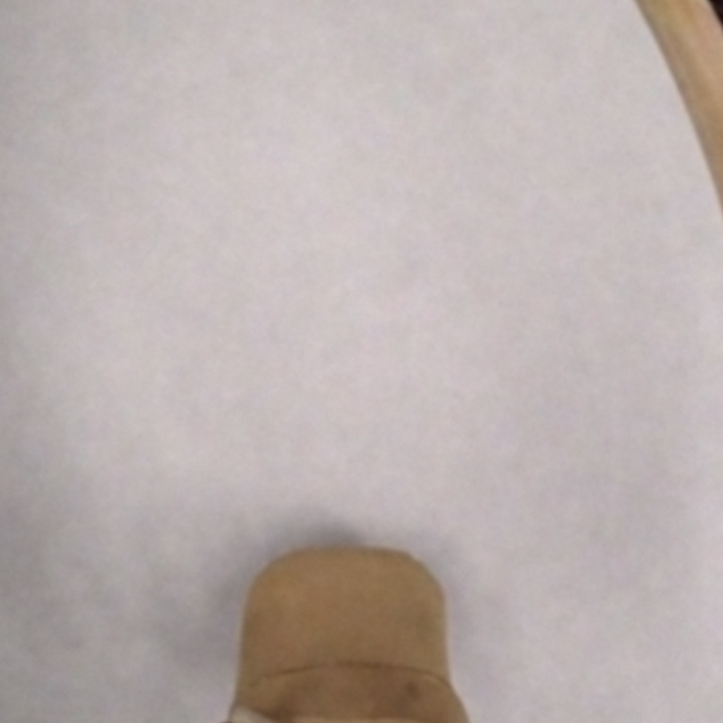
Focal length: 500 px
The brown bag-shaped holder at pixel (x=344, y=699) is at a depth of 8.6 centimetres.
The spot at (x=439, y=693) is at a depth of 9.3 centimetres.
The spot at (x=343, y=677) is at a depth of 9.2 centimetres.
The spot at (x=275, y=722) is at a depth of 8.0 centimetres.
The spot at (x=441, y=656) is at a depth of 10.9 centimetres.
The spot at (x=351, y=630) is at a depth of 11.0 centimetres.
